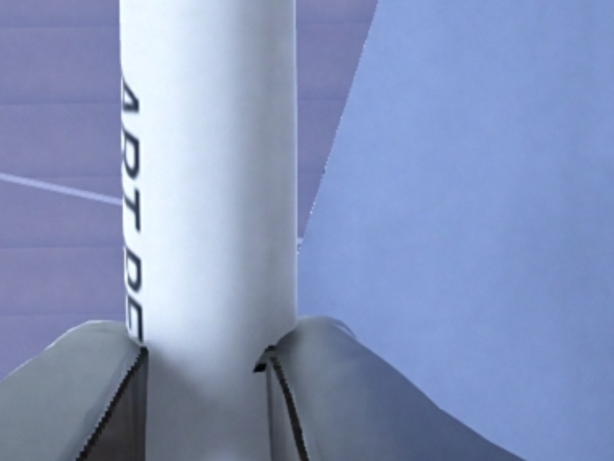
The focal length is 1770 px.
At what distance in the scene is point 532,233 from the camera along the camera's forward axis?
6.34 inches

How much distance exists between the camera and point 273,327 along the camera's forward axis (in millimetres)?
115

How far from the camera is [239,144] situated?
0.11 meters

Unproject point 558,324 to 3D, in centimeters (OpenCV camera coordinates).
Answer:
(2.3, 0.9, 16.6)

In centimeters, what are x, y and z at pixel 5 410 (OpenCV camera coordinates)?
(-1.6, 1.0, 9.4)

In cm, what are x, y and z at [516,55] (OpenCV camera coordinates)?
(1.8, -1.5, 15.2)

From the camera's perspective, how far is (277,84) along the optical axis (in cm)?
10.9

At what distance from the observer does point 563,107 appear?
15.5 centimetres

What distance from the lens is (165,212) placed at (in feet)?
0.36

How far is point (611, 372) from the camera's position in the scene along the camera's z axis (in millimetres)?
169

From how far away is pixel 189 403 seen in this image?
0.12 m

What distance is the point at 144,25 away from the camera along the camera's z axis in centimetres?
10.6
